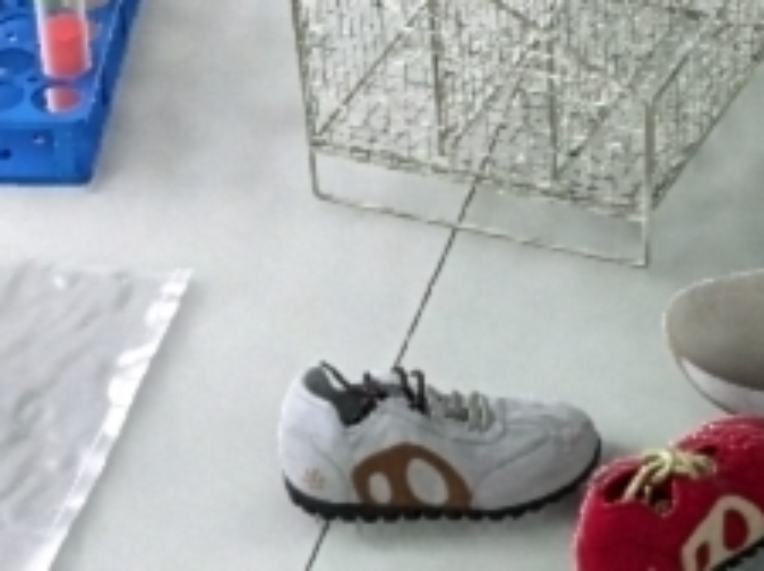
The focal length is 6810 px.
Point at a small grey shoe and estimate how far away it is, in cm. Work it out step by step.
Position in the image: (337, 446)
Endpoints: (278, 439), (600, 453)
Apparent span = √((600 − 278)² + (453 − 439)²) = 322 px
Actual span ≈ 17.5 cm
Distance from the camera = focal length × actual span / apparent span = 6810 × 17.5 / 322 = 370.1 cm
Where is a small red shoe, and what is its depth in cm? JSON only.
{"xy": [697, 521], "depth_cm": 359.1}
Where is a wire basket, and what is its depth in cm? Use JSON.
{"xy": [680, 11], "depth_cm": 400.7}
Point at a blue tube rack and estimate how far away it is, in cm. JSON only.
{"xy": [79, 137], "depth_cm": 399.3}
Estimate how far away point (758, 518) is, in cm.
363.3
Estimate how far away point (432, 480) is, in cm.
366.2
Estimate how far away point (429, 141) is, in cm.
392.3
